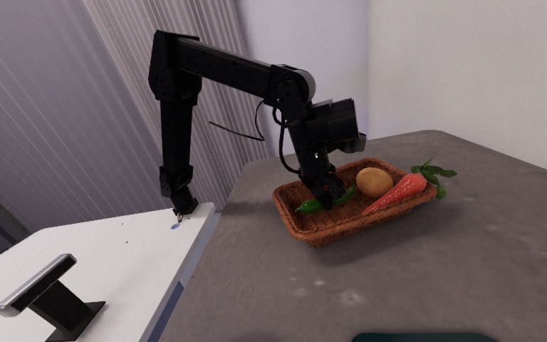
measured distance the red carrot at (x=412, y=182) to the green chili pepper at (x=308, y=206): 8 in
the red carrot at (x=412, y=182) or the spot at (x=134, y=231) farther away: the spot at (x=134, y=231)
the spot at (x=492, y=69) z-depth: 19 in
